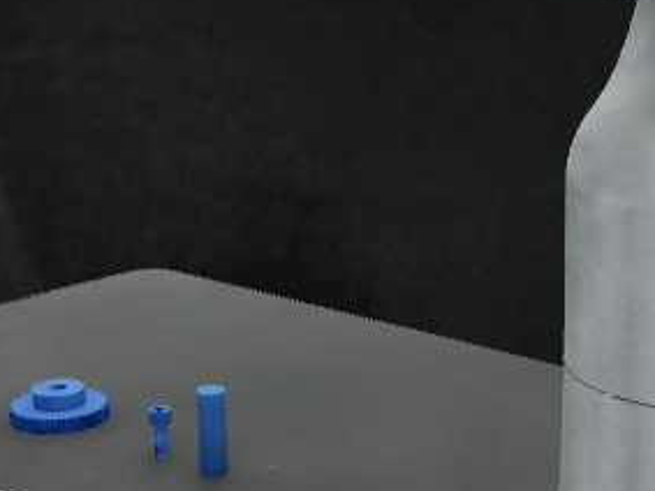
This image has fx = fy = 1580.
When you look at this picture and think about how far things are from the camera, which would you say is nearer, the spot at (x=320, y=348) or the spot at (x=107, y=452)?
the spot at (x=107, y=452)
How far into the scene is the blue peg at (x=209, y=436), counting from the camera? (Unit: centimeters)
87.2 cm
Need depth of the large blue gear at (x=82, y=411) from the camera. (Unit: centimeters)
96.3 cm
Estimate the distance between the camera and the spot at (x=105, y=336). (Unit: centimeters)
114.7 cm
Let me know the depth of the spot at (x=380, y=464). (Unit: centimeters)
89.3 cm
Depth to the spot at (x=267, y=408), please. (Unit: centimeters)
98.7 cm
